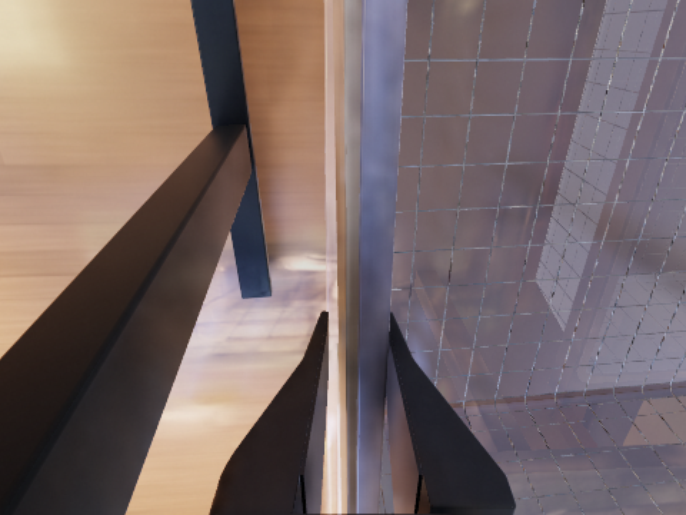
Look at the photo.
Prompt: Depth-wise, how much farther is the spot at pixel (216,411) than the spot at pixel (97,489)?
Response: 90.3 cm

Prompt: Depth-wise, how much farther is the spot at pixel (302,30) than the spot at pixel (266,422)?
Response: 58.3 cm

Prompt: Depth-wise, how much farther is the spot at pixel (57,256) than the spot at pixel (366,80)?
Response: 75.4 cm

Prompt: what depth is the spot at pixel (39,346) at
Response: 20.6 cm

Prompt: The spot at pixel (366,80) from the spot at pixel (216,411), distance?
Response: 112.6 cm

